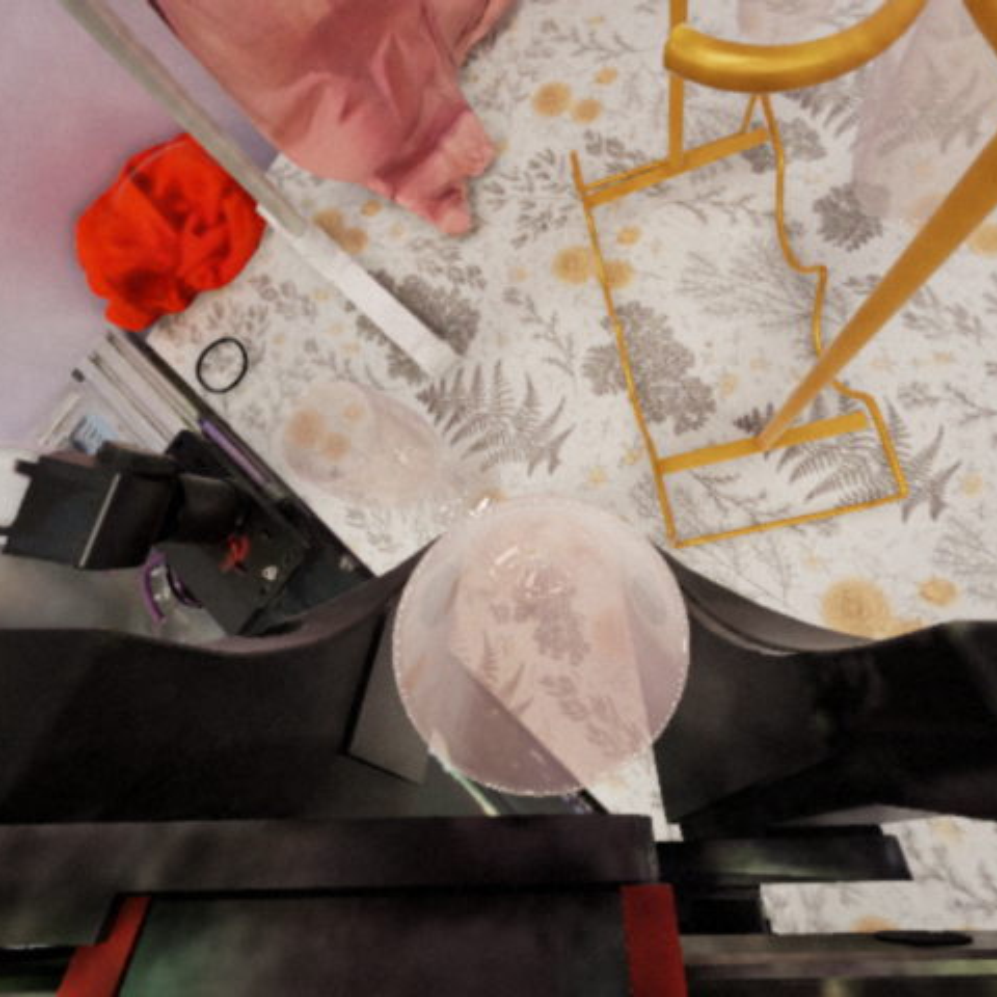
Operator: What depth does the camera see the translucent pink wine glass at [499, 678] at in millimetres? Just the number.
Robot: 126
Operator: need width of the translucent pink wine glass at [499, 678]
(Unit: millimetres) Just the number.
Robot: 53
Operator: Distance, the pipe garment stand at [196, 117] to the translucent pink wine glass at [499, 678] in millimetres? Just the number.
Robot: 442
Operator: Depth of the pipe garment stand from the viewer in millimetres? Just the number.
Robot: 321
